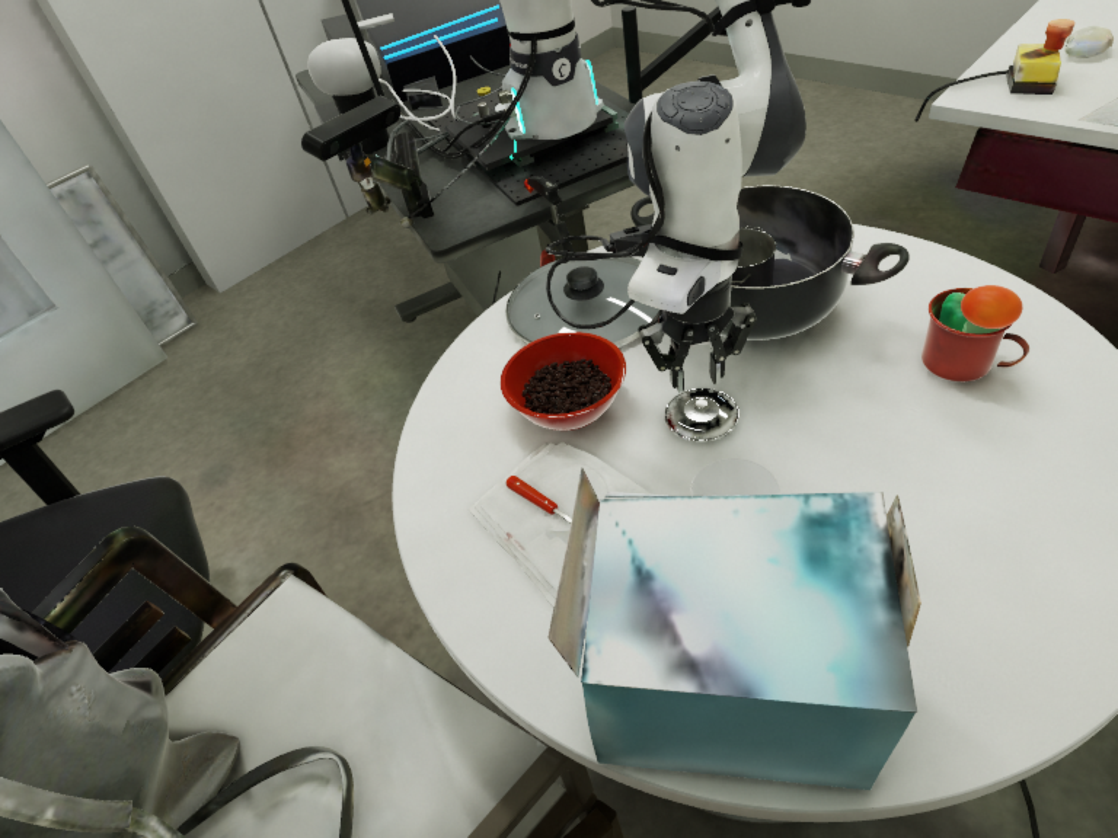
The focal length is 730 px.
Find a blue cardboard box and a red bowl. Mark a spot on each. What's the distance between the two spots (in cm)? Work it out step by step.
Blue cardboard box: pixel (715, 664), depth ~ 53.5 cm
Red bowl: pixel (521, 361), depth ~ 98.3 cm
Difference across the image ~ 30.3 cm
Depth difference = 98.3 - 53.5 = 44.8 cm
Straight-line distance = sqrt(difference across the image**2 + depth difference**2) = sqrt(30.3**2 + 44.8**2) = 54.1 cm
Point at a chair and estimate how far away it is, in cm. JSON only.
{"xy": [61, 601], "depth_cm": 82.6}
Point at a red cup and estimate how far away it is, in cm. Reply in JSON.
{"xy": [977, 351], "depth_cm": 86.3}
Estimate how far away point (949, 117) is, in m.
1.410
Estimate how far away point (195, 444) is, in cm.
217.2
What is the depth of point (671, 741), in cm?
59.4
